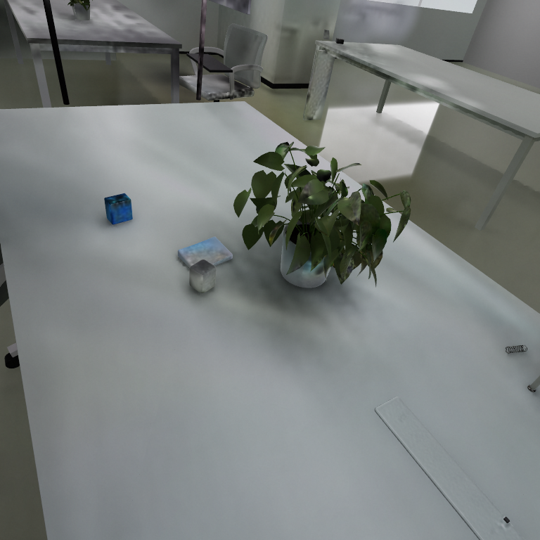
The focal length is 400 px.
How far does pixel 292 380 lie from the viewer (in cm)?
79.3

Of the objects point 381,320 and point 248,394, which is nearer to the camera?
point 248,394

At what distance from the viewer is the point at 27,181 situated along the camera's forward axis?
121.8 centimetres

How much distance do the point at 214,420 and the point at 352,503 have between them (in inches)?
10.34

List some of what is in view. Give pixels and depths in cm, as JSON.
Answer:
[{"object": "green plant", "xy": [314, 252], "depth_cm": 85.9}, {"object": "small blue box", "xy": [114, 203], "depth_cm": 107.1}, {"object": "small grey block", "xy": [207, 281], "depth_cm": 92.4}]

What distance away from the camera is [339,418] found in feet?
2.435

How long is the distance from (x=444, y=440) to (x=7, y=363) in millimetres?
1539

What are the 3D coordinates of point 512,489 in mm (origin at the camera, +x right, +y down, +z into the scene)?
(418, 379, 683)

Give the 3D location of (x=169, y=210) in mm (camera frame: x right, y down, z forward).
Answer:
(-306, -180, 1203)

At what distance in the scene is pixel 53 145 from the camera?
142.1 centimetres

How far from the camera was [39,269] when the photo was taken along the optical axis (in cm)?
93.1

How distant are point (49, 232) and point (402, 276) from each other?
962 mm

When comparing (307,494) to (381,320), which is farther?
(381,320)

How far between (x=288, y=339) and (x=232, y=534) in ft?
1.274

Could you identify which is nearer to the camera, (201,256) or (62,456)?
(62,456)

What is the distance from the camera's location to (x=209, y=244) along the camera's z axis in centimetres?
106.5

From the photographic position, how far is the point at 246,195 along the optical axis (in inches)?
38.89

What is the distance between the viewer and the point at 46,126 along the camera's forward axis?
5.048ft
